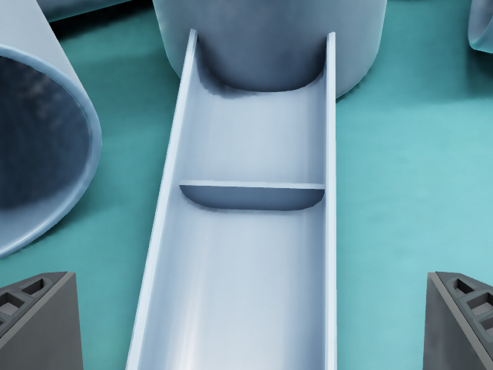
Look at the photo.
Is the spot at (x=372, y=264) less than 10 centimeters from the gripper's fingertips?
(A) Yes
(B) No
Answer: (A) Yes
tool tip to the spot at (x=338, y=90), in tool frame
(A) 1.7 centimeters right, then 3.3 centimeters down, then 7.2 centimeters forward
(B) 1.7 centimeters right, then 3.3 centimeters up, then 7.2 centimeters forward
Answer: (B) 1.7 centimeters right, then 3.3 centimeters up, then 7.2 centimeters forward
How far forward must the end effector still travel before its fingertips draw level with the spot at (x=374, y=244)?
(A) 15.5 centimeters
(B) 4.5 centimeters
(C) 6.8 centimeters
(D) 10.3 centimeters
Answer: (B) 4.5 centimeters
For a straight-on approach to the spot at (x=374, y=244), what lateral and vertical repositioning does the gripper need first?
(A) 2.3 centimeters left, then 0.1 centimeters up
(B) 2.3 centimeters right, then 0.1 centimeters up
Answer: (B) 2.3 centimeters right, then 0.1 centimeters up
